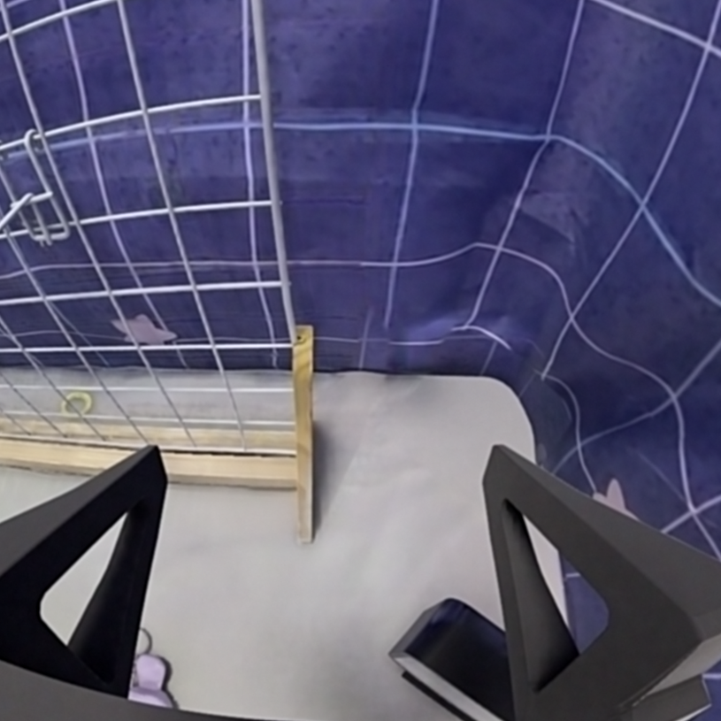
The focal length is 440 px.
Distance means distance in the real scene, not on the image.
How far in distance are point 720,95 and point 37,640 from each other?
0.310 m

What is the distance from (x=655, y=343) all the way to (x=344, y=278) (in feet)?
0.779

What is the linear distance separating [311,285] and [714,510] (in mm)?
333

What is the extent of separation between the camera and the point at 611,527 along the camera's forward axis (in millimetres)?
64

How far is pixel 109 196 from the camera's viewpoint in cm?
26.2

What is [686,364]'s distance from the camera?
22.4 cm

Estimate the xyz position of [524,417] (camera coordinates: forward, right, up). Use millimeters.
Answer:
(475, 185, -62)

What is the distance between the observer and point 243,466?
38.1 centimetres

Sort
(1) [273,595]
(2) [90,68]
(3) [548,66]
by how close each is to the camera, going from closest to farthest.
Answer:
(2) [90,68]
(3) [548,66]
(1) [273,595]

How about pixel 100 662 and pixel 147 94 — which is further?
pixel 147 94

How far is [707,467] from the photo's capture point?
0.198m

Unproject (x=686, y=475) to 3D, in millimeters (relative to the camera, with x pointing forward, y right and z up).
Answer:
(218, 204, -68)

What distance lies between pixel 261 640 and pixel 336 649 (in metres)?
0.064

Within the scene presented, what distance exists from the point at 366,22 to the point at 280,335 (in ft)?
0.959

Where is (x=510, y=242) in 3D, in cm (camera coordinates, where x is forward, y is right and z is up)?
(35.7, 12.8, 10.0)

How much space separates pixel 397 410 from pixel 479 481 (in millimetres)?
115

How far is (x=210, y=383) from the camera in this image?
474 millimetres

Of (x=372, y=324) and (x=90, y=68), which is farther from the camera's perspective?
(x=372, y=324)

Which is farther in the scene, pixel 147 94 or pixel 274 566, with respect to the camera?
pixel 274 566

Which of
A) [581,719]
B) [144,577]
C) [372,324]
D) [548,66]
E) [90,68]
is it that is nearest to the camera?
[581,719]

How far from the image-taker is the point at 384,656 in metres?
0.313

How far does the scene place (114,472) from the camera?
86mm

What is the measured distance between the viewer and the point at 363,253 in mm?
327
